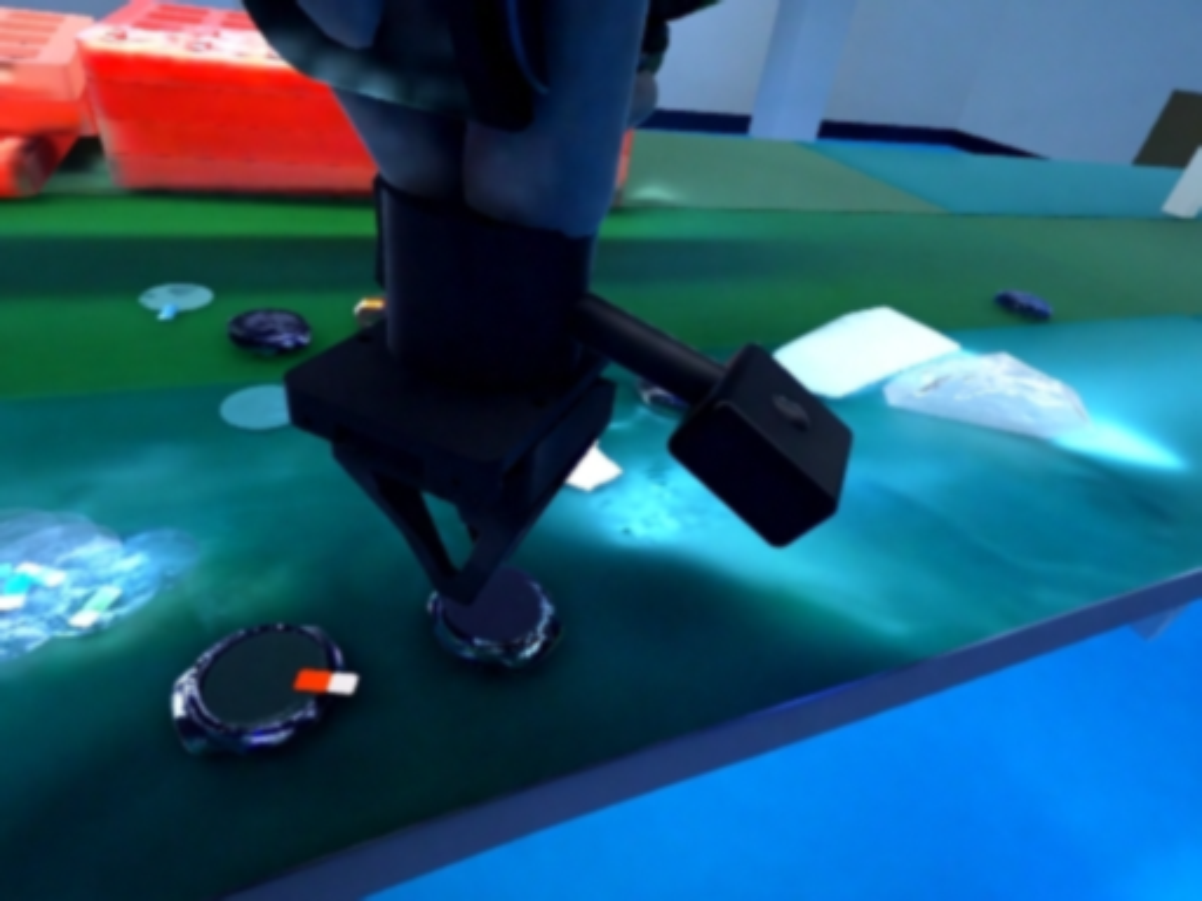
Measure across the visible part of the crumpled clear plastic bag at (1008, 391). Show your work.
Real span ~ 14.0 cm
Endpoints: (908, 371), (1086, 408)
Span in the image = sqrt((1086 - 908)**2 + (408 - 371)**2) = 182 px
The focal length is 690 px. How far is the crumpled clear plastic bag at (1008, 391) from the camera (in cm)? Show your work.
Distance = focal length * real span / span in the image = 690 * 14.0 / 182 = 53.1 cm
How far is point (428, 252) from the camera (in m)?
0.17
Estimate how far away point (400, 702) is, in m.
0.25
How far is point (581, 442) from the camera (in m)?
0.22
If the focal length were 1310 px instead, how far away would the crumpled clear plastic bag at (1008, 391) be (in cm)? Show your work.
Distance = focal length * real span / span in the image = 1310 * 14.0 / 182 = 100.8 cm
